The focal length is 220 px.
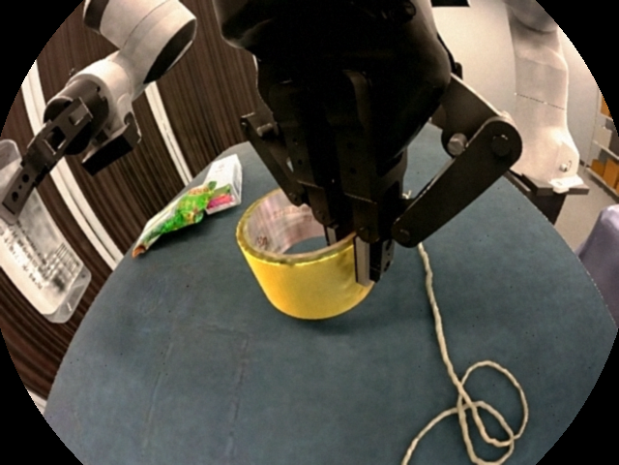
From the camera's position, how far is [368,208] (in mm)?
84

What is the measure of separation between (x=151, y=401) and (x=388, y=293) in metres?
0.238

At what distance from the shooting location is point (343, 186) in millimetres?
79

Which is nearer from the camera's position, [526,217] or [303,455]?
[303,455]

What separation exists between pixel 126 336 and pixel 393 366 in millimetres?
282

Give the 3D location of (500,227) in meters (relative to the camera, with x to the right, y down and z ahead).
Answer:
(0.232, -0.006, 0.201)

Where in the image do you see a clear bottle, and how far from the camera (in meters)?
[66, 273], 0.096 meters

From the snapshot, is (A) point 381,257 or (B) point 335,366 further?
(B) point 335,366

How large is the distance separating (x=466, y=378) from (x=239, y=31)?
0.702ft

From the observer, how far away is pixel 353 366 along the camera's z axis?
137 millimetres

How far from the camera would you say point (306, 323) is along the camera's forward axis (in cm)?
17.4

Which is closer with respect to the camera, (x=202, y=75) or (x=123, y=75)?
(x=123, y=75)

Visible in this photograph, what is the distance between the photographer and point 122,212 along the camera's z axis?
24.06 inches

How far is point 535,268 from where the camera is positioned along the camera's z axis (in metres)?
0.145

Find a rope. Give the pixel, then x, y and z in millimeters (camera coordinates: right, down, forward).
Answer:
[437,322], at (97, 68, 141)

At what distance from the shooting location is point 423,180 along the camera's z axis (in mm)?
312

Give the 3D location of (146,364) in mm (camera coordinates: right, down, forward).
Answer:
(-162, 131, 153)

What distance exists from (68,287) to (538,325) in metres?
0.383

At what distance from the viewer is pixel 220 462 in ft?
0.282

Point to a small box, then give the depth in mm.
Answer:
(221,169), 420 mm

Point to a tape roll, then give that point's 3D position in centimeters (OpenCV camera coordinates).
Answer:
(325,280), at (0.8, 2.5, 11.3)
